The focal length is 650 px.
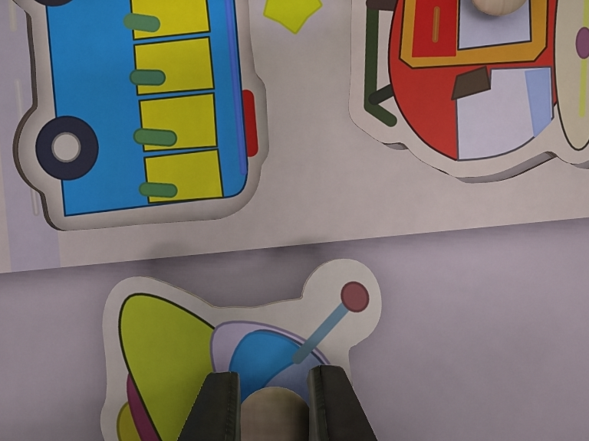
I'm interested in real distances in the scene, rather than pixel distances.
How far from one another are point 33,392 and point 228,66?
8.6 centimetres

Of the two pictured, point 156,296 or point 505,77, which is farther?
point 505,77

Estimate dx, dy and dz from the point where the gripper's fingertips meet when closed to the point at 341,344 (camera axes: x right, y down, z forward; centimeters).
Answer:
(1.1, -0.5, 1.0)

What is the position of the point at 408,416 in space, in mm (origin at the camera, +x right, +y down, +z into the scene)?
(26, 45, 149)

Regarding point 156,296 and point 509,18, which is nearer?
point 156,296

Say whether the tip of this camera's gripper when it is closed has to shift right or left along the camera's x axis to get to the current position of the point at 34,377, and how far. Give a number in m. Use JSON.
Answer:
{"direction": "left", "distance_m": 0.056}

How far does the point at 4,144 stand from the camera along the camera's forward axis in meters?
0.139

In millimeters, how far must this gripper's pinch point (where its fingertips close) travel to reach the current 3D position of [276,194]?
51

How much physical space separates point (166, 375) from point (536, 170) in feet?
0.294

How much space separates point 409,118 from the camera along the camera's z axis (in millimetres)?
141

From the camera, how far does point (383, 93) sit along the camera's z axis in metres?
0.141

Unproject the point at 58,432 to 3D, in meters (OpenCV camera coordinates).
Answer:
(-0.054, 0.048, 0.147)

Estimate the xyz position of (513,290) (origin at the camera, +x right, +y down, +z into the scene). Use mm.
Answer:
(50, 16, 149)

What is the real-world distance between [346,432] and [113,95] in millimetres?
94

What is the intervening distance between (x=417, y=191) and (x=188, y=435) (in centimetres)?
8.0

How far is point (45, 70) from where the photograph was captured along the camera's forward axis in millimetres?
142

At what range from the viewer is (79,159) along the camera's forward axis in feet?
0.469

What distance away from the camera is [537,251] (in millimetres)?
149

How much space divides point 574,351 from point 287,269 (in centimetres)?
6.8

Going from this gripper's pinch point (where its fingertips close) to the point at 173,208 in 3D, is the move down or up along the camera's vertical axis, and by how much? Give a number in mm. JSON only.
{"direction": "up", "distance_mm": 29}

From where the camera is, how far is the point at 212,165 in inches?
5.66

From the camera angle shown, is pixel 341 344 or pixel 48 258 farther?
pixel 48 258

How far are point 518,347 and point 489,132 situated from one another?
0.050 m

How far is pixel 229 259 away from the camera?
0.483 feet

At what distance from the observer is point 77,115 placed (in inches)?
5.62
